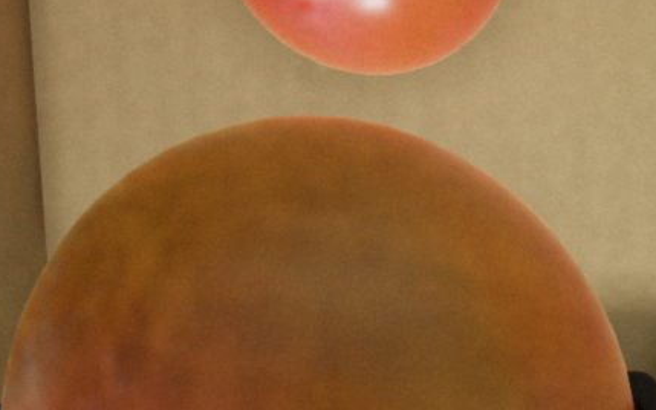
sensor-to-pixel (473,204) distance: 9 centimeters
sensor-to-pixel (496,113) distance: 26 centimeters
sensor-to-pixel (14,173) distance: 26 centimeters
sensor-to-pixel (506,184) distance: 26 centimeters
sensor-to-pixel (294,274) distance: 9 centimeters
sensor-to-pixel (81,126) distance: 26 centimeters
depth to pixel (113,193): 10 centimeters
measured distance pixel (113,193) to pixel (473,204): 3 centimeters
